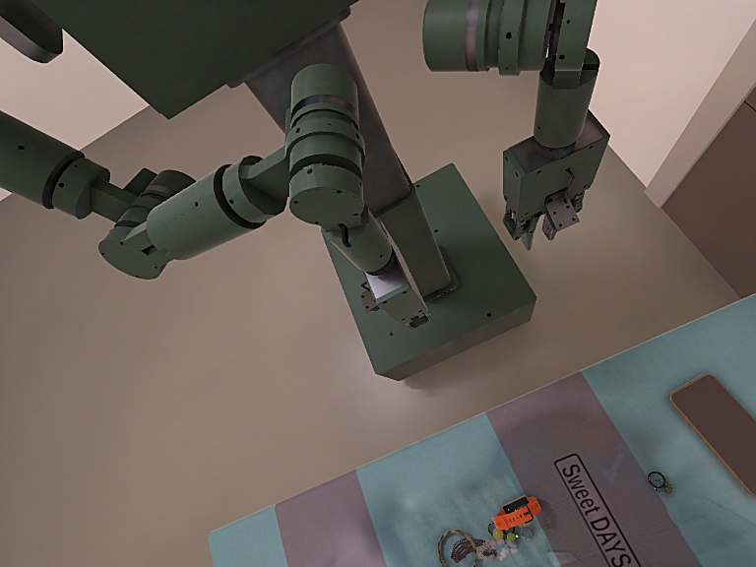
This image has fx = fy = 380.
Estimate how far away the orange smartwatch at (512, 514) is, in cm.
57.8
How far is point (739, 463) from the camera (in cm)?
54.3
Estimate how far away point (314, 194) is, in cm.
26.7
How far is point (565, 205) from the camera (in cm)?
44.6
